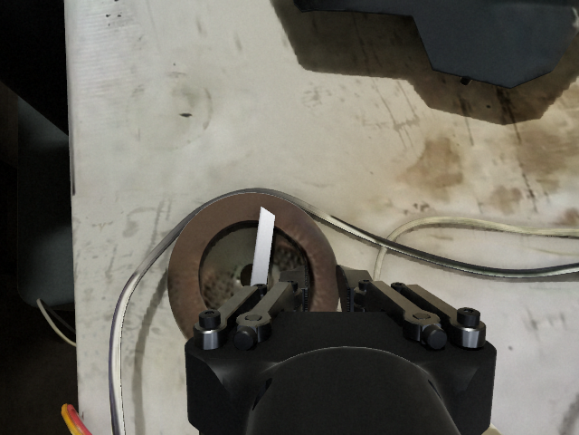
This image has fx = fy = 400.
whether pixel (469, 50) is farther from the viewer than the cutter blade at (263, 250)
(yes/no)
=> Yes.
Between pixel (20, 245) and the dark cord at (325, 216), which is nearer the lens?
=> Should be the dark cord at (325, 216).
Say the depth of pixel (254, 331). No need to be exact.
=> Somewhere near 12 centimetres.
